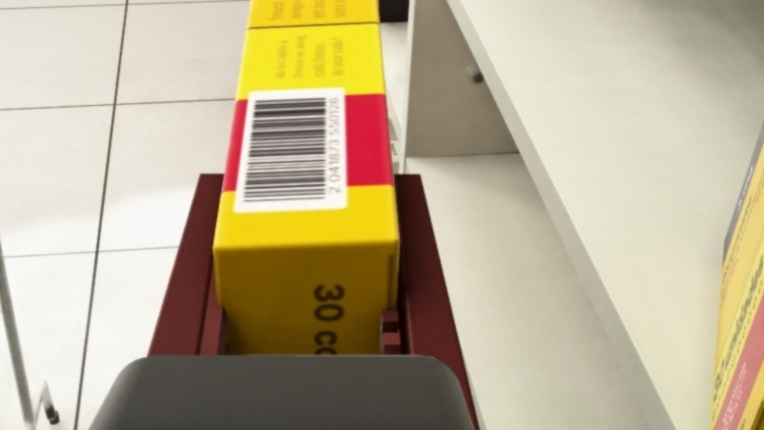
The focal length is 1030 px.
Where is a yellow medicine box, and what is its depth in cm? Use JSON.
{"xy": [322, 67], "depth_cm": 15.9}
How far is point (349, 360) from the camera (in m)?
0.069
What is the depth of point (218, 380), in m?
0.066
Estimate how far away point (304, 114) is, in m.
0.147
